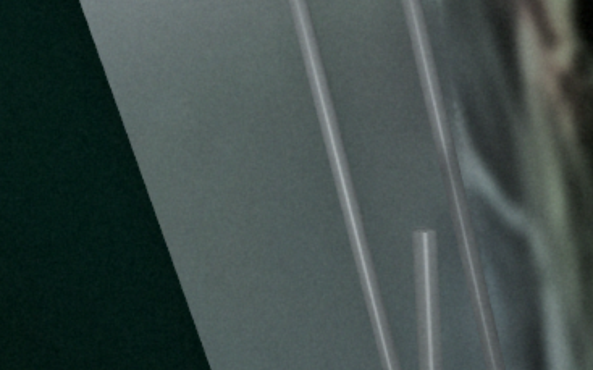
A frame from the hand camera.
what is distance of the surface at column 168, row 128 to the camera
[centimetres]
22.4 centimeters
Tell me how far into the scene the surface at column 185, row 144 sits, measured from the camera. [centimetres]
22.3 centimeters
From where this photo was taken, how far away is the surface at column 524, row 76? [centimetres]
19.8 centimeters
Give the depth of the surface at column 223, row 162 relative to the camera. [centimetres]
22.1 centimeters
